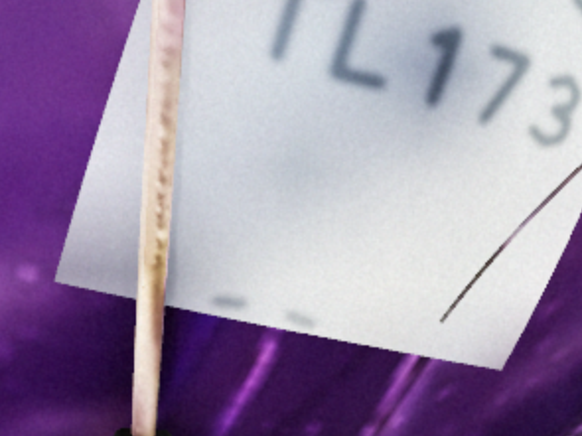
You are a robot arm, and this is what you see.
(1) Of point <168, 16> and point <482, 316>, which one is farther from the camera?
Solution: Point <482, 316>
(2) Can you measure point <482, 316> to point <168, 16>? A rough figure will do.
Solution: 7 cm
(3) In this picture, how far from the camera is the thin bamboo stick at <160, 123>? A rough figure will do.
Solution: 7 cm
